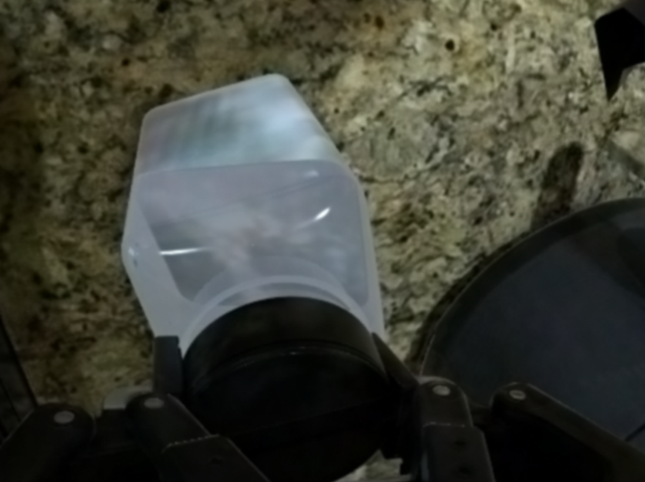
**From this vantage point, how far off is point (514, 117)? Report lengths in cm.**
~33.9 centimetres.

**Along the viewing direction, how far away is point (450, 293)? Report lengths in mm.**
~397 millimetres.

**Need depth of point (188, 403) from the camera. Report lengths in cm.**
~12.3 centimetres.

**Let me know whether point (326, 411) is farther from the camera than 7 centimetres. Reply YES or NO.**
YES.

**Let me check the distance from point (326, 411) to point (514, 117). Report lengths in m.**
~0.264 metres.

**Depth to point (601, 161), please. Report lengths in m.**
~0.375 metres.

